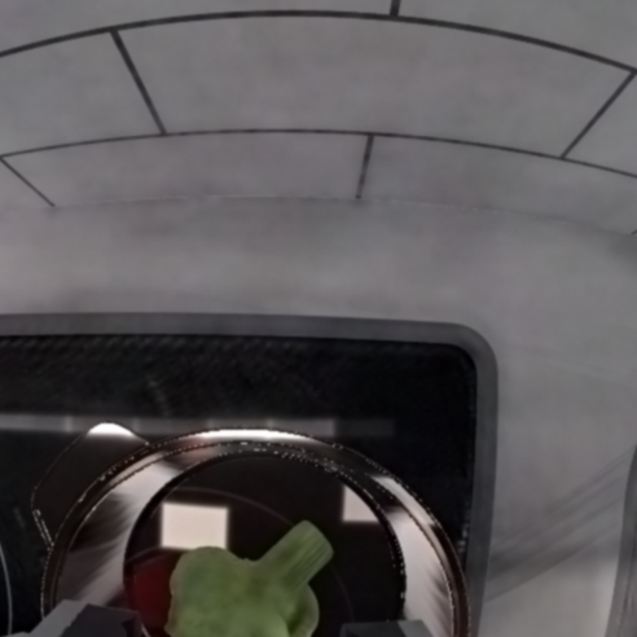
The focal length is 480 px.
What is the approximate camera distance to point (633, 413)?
130mm

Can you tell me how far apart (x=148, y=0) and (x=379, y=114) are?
5.5cm

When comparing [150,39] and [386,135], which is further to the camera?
[386,135]

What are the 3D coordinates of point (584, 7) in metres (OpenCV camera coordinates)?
(0.047, -0.054, 0.061)

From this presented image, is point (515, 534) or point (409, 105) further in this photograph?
point (515, 534)

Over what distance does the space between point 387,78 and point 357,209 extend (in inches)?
2.16

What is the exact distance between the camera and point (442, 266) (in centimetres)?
13.8

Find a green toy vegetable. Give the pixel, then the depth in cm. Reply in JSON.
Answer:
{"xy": [263, 629], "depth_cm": 8.0}

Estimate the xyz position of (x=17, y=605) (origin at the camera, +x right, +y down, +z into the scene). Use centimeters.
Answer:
(-9.1, 8.6, 10.5)

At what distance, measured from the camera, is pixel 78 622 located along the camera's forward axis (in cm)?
5.8

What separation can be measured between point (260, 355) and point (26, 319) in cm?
7.4

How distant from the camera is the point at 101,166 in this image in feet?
0.389

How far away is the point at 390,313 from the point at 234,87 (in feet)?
0.240

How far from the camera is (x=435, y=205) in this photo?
0.142 m

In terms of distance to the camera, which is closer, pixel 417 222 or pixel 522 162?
pixel 522 162

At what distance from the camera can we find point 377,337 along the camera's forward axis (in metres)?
0.127

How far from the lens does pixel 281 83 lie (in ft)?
0.298

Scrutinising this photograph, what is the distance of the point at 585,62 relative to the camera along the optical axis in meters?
0.075
